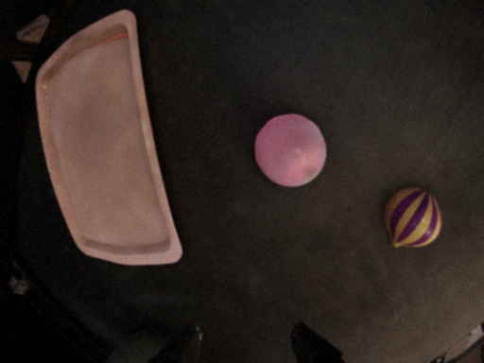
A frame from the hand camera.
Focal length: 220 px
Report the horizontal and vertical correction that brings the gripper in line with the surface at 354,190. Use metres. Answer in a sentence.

You'd go 0.078 m to the right and 0.062 m up.

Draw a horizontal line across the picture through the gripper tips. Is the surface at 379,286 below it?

Nope.

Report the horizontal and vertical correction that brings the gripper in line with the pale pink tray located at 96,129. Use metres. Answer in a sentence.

You'd go 0.127 m to the left and 0.109 m up.

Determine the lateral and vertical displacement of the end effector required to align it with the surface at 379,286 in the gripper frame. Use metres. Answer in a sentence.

The alignment correction needed for the surface at 379,286 in the end effector's frame is 0.128 m to the right and 0.034 m down.

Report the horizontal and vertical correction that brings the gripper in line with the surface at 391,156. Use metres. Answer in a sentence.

You'd go 0.105 m to the right and 0.088 m up.

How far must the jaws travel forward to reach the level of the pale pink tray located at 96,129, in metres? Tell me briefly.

Close to 0.084 m.

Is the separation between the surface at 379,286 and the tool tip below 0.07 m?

nope

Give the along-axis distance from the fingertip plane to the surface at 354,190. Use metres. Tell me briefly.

About 0.059 m.

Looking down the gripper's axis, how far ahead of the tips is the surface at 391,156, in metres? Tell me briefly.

Approx. 0.052 m.

